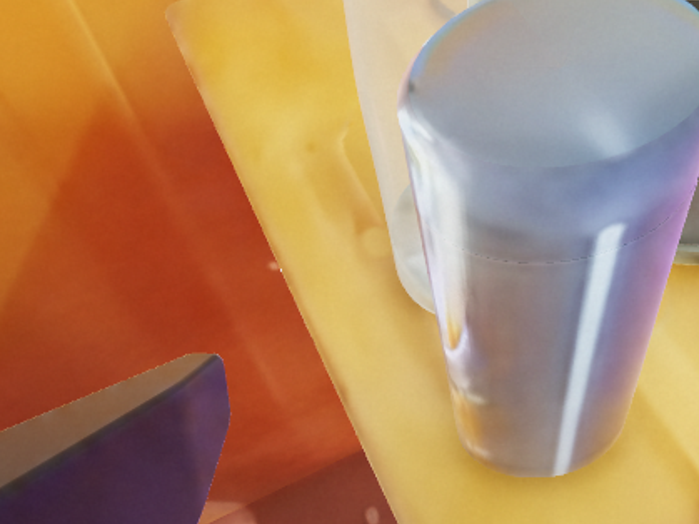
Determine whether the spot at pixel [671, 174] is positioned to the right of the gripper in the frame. yes
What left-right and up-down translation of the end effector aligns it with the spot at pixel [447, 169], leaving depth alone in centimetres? left by 1.7 cm and up by 1.7 cm
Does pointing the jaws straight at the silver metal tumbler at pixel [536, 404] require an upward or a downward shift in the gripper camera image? down
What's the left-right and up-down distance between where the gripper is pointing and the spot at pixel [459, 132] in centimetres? left by 1.5 cm and up by 2.3 cm
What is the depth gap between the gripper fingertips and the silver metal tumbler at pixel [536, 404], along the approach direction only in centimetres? 12.0 cm
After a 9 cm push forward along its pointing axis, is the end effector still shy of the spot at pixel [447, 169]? no
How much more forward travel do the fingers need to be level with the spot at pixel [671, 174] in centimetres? 6.3 cm
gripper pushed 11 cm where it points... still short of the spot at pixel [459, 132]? no
